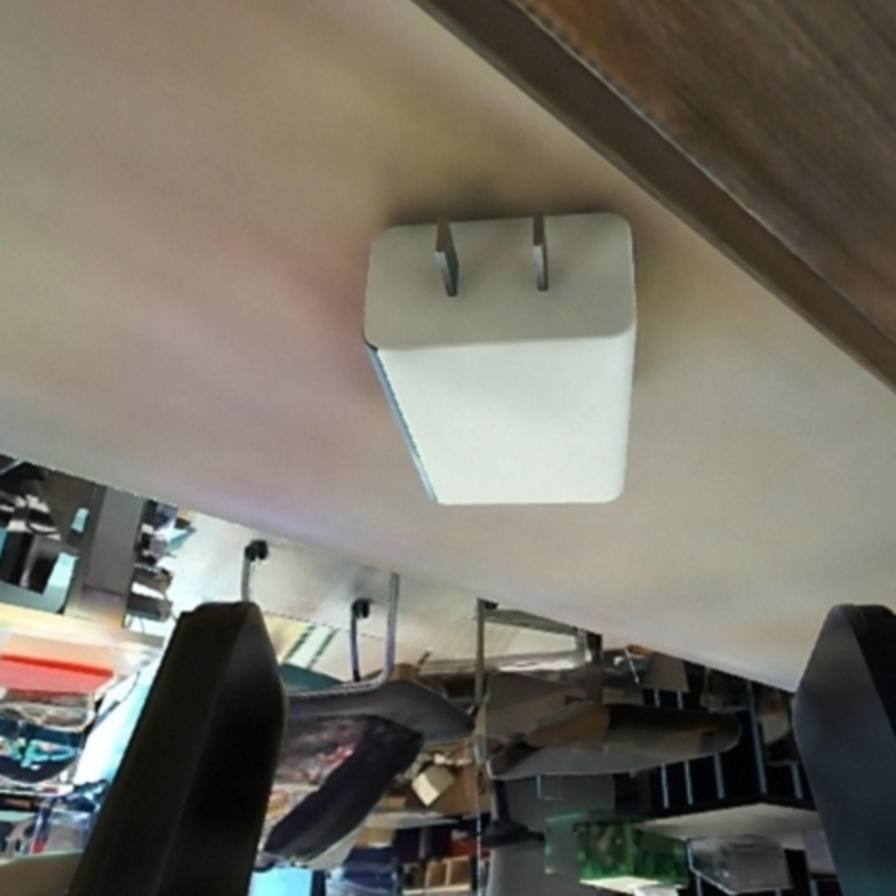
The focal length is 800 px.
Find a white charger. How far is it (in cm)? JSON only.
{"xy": [538, 345], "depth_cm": 10.9}
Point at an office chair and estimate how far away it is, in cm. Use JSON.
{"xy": [579, 746], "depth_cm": 194.3}
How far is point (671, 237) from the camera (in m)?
0.123
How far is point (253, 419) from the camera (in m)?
0.170
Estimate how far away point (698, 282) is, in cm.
13.2
